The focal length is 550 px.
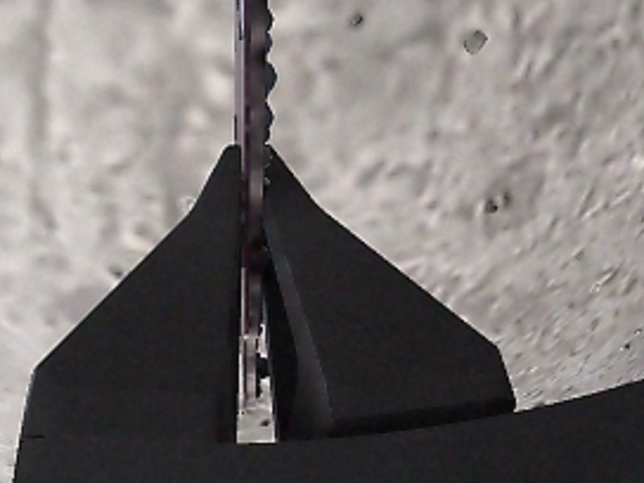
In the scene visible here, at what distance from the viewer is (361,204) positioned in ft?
1.302

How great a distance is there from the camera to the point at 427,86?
340mm

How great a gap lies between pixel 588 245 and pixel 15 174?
0.513 metres

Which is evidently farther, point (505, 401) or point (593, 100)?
point (593, 100)

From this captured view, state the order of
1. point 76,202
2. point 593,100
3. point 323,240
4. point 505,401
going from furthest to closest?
point 593,100 → point 76,202 → point 323,240 → point 505,401

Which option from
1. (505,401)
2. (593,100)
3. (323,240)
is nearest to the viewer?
(505,401)

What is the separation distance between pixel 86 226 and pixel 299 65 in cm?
18.3

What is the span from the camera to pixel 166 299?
6.1cm

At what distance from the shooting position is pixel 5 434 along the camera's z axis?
533 mm

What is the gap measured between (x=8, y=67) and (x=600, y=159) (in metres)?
0.458

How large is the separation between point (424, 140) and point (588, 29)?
147mm

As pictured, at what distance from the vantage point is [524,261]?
1.641ft

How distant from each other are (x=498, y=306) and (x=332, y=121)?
0.301 m

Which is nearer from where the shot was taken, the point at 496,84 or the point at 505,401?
the point at 505,401

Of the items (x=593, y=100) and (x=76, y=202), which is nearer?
(x=76, y=202)

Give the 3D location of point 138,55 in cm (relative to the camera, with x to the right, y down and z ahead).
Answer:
(-10.2, -10.2, 28.0)

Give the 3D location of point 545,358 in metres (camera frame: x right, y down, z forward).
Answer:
(0.288, 0.159, 0.663)

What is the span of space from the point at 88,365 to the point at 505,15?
340 millimetres

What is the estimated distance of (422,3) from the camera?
11.78 inches

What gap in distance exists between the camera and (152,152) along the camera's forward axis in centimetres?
32.6

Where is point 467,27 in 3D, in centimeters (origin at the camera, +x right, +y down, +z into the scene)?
(9.5, -13.0, 31.7)

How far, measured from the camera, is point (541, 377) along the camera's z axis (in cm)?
70.1

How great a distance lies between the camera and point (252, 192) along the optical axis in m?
0.089
